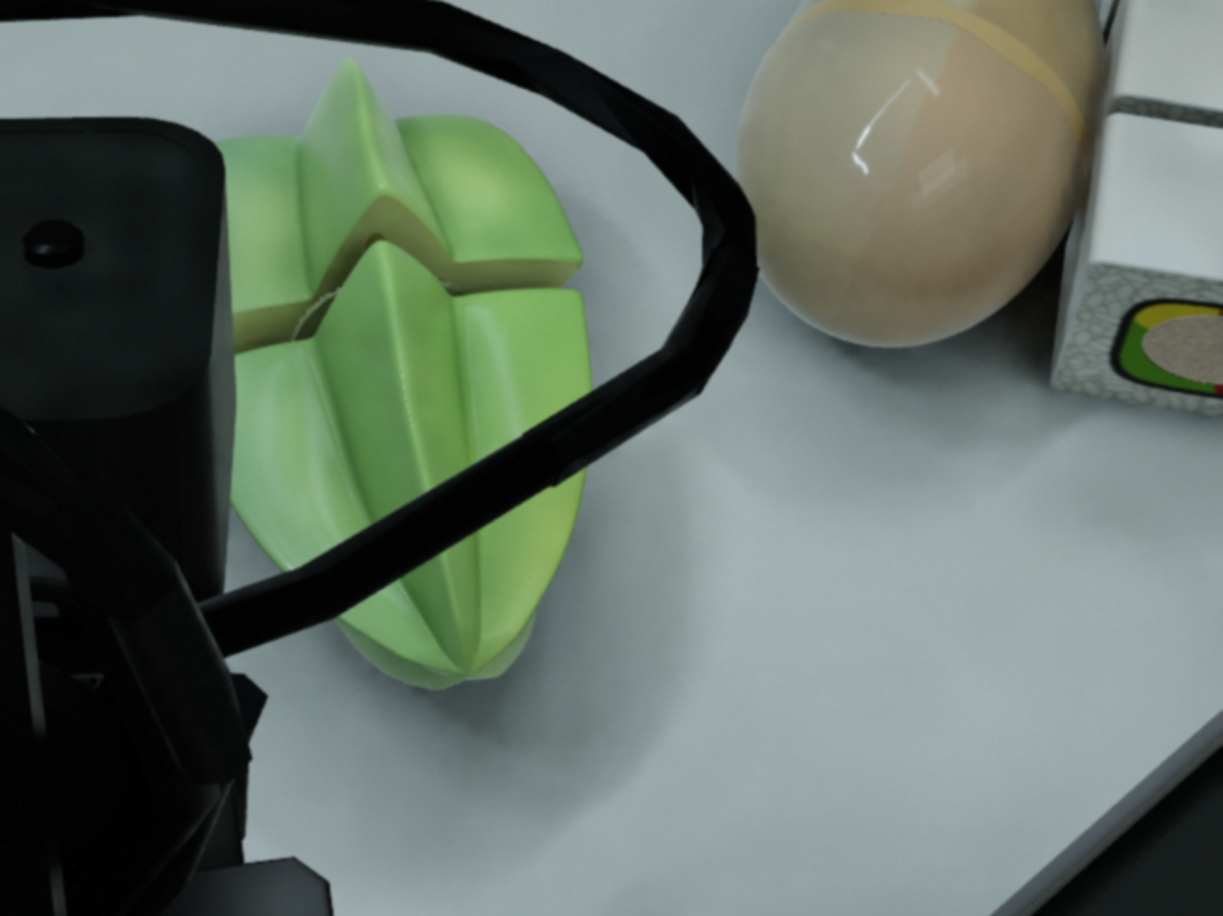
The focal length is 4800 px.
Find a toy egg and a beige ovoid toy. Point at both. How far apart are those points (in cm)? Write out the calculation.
Toy egg: at (1053, 24), depth: about 59.0 cm
Beige ovoid toy: at (896, 232), depth: about 57.6 cm
Offset in the image plane: about 3.3 cm
Depth offset = 59.0 - 57.6 = 1.4 cm
Distance = sqrt(offset in the image plane^2 + depth offset^2) = sqrt(3.3^2 + 1.4^2) = 3.6 cm
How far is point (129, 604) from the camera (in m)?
0.261
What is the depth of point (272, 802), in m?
0.583
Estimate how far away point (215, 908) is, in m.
0.309
